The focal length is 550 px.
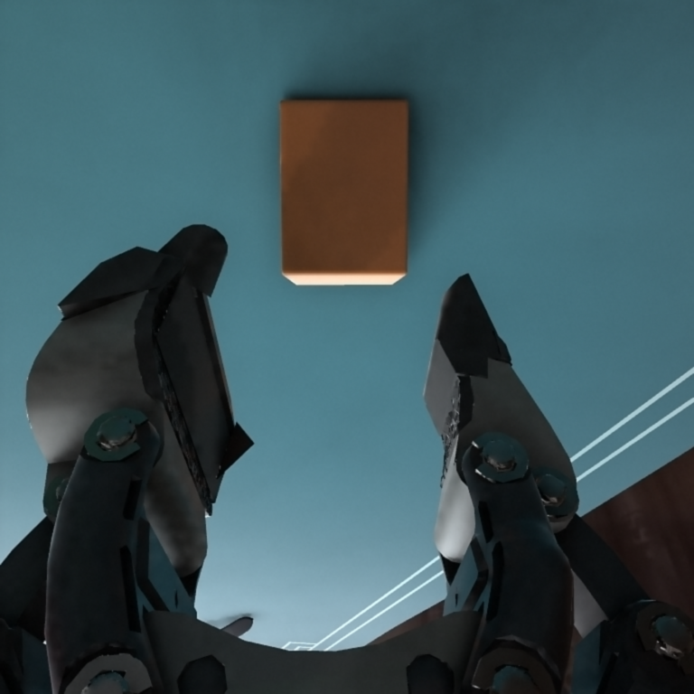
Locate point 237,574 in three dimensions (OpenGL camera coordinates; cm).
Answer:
(-7.4, -15.4, -37.2)

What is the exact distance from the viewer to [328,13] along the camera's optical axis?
11.9 centimetres

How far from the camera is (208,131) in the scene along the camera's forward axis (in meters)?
0.138

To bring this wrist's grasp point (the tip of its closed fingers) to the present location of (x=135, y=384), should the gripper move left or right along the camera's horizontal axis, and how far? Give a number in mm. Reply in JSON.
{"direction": "left", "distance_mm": 29}

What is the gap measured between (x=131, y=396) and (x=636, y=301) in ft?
0.543

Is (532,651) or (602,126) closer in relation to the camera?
(532,651)

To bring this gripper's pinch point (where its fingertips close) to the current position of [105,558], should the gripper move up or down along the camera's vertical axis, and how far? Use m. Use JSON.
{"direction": "down", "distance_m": 0.036}

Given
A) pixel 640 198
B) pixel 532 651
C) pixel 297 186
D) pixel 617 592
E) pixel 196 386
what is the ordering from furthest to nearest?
pixel 640 198
pixel 297 186
pixel 196 386
pixel 617 592
pixel 532 651

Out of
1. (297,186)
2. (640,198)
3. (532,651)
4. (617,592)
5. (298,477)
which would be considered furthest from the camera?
(298,477)

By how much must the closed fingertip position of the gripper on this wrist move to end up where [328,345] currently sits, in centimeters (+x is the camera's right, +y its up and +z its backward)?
(-0.4, -1.1, -6.8)

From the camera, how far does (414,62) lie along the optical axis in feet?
0.416

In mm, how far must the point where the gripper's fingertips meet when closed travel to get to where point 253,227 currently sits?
44

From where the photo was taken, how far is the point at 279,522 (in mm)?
311

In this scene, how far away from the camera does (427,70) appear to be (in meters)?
0.128

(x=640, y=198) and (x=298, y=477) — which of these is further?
(x=298, y=477)

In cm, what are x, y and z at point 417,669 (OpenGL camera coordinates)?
(0.8, -3.7, -6.4)

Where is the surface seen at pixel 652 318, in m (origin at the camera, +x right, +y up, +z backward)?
(0.106, 0.010, -0.190)

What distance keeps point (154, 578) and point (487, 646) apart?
0.043 m

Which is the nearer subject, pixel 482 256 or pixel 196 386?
pixel 196 386

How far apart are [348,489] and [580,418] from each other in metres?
0.118

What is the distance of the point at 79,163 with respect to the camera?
0.474 feet

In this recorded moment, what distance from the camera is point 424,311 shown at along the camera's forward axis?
0.187 m

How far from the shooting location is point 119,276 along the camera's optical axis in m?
0.088

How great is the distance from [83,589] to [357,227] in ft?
0.316

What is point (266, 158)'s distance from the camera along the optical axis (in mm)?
144

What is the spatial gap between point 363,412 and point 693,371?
13.0 cm

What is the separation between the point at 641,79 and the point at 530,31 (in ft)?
0.101
